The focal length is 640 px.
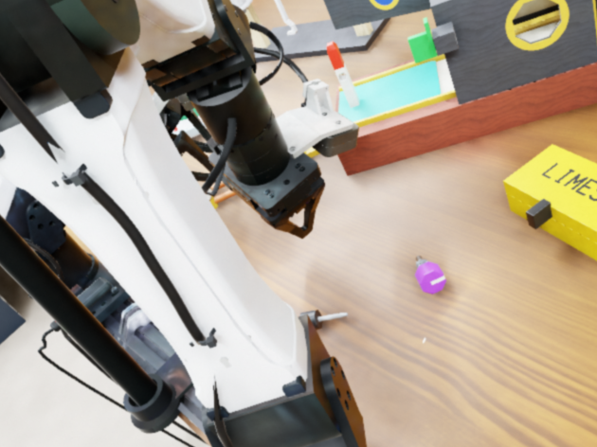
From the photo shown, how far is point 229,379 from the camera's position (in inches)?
13.49

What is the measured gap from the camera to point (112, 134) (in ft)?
0.837

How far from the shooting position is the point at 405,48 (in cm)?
97.8

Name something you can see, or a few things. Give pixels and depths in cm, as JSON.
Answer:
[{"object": "teal rectangular sheet", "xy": [409, 92], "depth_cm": 77.5}, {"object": "thumbscrew", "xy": [430, 285], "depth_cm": 58.8}]

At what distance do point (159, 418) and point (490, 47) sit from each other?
49.9 cm

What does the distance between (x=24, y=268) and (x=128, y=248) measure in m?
0.249

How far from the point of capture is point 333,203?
2.528 ft

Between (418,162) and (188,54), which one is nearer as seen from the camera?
(188,54)

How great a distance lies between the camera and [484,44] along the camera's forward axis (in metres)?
0.671

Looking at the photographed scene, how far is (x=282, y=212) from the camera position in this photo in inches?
23.50

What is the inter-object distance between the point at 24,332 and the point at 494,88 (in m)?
2.040

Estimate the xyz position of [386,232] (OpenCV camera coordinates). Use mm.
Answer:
(95, 10, 692)

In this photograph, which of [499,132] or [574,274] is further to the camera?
[499,132]

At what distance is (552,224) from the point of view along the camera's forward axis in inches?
22.78

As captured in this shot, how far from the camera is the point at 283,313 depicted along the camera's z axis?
0.365 meters

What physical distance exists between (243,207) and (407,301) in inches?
12.22

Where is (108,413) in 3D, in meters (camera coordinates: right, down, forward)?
(-0.536, 0.538, 1.804)

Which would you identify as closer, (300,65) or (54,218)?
(54,218)
